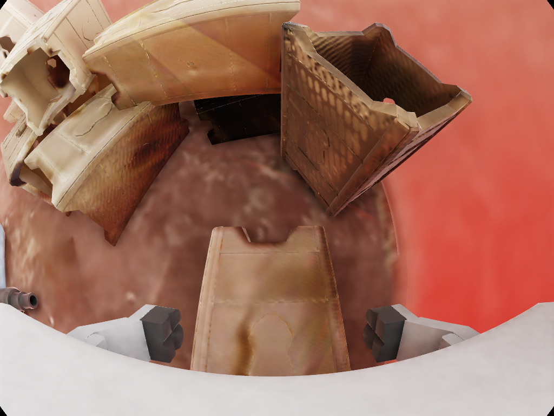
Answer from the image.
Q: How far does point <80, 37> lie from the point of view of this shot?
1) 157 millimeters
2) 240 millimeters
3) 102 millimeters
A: 3
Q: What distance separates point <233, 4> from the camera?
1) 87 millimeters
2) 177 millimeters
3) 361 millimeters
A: 1
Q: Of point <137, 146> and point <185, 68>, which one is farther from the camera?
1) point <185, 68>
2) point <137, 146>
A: 2
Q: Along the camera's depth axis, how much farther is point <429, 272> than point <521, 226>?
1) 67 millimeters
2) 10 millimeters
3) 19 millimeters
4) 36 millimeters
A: 1
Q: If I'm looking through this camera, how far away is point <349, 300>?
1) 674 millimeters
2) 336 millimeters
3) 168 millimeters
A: 3
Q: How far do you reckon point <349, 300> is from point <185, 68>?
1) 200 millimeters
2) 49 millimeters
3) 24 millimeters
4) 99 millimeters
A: 1
